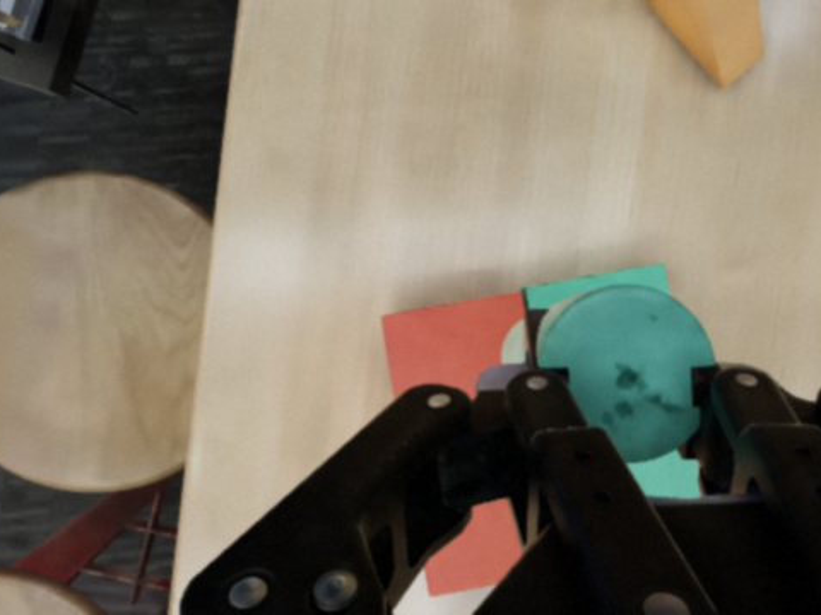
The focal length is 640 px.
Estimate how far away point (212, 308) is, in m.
0.367
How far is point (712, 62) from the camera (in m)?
0.364
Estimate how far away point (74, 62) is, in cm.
49.7
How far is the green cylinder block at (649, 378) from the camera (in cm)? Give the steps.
Real size ≈ 3.7 cm
Edges: (576, 295), (695, 430)
Apparent size = √((695 − 576)² + (430 − 295)²) = 180 px
Distance = focal length × real size / apparent size = 640 × 3.7 / 180 = 13.2 cm
